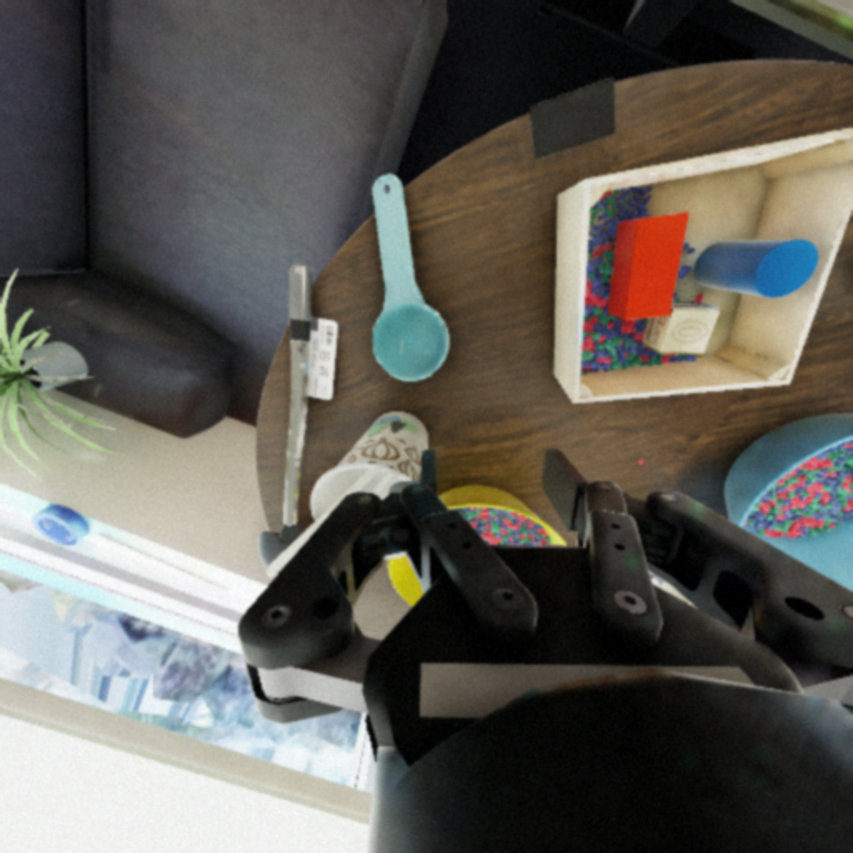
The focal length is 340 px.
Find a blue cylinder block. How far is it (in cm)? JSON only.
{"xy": [745, 260], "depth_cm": 19.5}
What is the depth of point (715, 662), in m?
0.065
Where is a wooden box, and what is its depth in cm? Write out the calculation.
Pixel: (718, 187)
Opposite edges: (695, 158), (716, 391)
Apparent size = sqrt((716 - 695)**2 + (391 - 158)**2) = 234 px
Real size ~ 13.6 cm
Distance = focal length * real size / apparent size = 340 * 13.6 / 234 = 19.8 cm
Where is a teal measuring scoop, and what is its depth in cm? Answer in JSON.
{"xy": [420, 332], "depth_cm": 28.4}
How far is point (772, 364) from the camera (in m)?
0.220
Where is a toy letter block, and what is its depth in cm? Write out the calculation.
Pixel: (683, 327)
Opposite edges: (674, 354), (686, 301)
Apparent size = sqrt((686 - 674)**2 + (354 - 301)**2) = 54 px
Real size ~ 3.6 cm
Distance = focal length * real size / apparent size = 340 * 3.6 / 54 = 22.7 cm
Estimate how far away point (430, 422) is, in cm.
32.7
